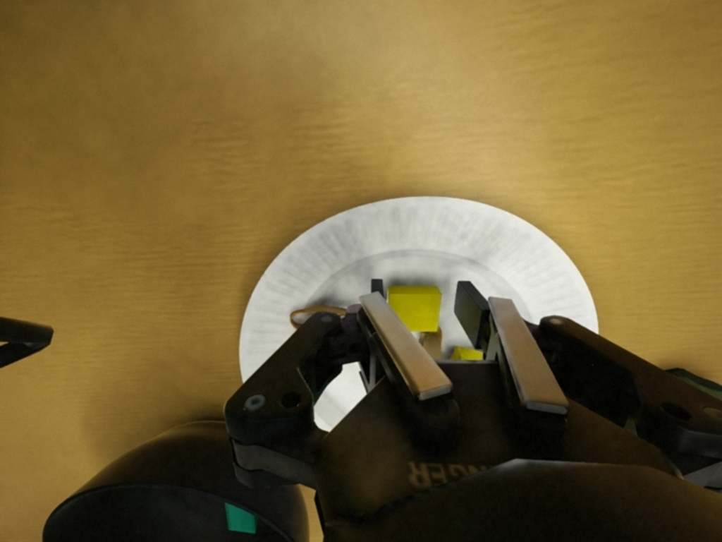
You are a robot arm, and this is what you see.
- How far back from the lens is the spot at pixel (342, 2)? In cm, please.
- approximately 13.3cm
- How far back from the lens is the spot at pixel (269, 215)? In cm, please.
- approximately 17.0cm
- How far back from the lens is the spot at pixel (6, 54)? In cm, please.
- approximately 14.4cm
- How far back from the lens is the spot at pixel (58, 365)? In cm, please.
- approximately 21.3cm
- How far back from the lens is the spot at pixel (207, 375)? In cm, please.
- approximately 21.3cm
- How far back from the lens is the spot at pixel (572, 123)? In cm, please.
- approximately 14.9cm
